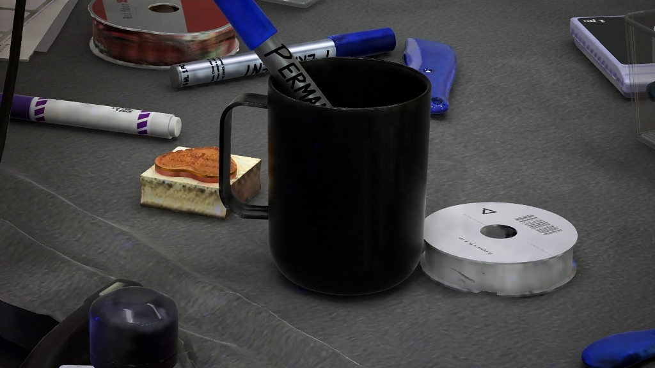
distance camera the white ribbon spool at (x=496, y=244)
approximately 1.29 m
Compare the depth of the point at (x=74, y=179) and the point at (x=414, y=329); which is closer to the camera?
the point at (x=414, y=329)
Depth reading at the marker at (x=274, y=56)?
approximately 1.26 m
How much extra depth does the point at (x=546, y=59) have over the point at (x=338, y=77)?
approximately 0.34 m
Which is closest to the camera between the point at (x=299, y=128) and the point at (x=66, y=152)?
the point at (x=299, y=128)
